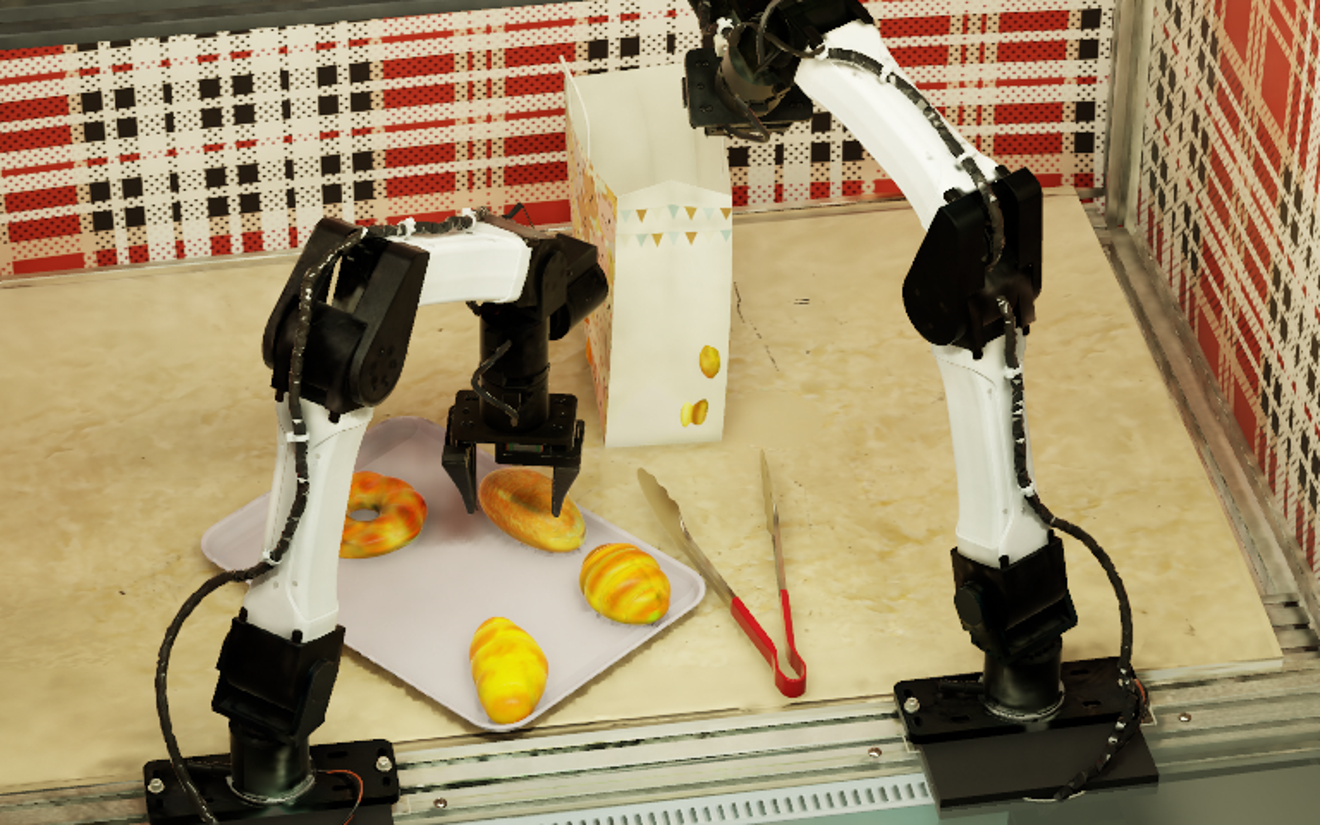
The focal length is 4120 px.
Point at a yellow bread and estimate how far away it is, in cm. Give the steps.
Position in the image: (511, 672)
Opposite edges: (470, 671), (548, 671)
Span in the image = 548 - 470 = 78 px
Actual span ≈ 6.4 cm
Depth = focal length * actual span / span in the image = 4120 * 6.4 / 78 = 338.1 cm
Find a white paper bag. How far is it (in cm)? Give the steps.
Position in the image: (650, 370)
Opposite edges: (641, 68), (668, 443)
Span in the image = sqrt((668 - 641)^2 + (443 - 68)^2) = 376 px
Actual span ≈ 33.7 cm
Depth = focal length * actual span / span in the image = 4120 * 33.7 / 376 = 369.3 cm
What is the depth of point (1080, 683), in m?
3.374
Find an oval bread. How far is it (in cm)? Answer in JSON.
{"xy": [506, 507], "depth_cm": 353.8}
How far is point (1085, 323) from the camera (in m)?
3.827
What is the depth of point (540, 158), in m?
3.965
